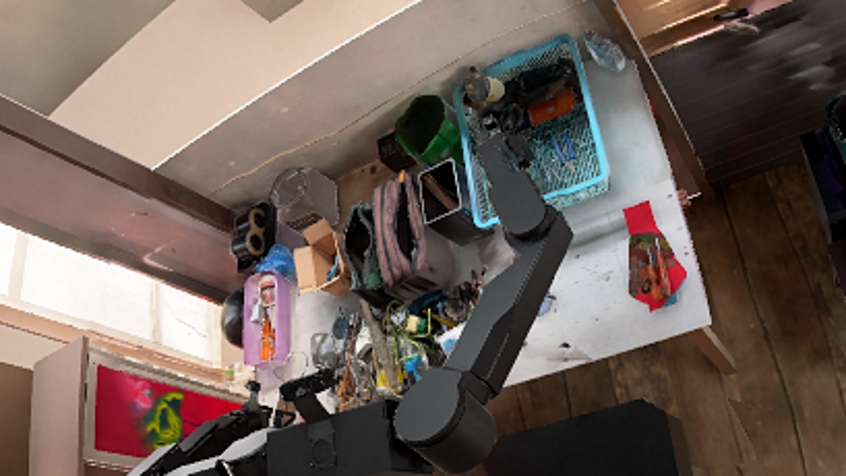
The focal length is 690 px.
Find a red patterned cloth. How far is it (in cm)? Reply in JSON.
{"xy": [644, 224], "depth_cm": 138.6}
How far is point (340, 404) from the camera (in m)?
1.632
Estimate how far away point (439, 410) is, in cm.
97.1
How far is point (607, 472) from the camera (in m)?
1.937
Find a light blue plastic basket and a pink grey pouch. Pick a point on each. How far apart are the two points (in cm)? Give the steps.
Light blue plastic basket: at (509, 61), depth ≈ 154.5 cm
Pink grey pouch: at (391, 239), depth ≈ 155.5 cm
Offset in the image plane ≈ 50.1 cm
Depth offset = 155.5 - 154.5 = 1.0 cm
Distance = sqrt(offset in the image plane^2 + depth offset^2) = sqrt(50.1^2 + 1.0^2) = 50.1 cm
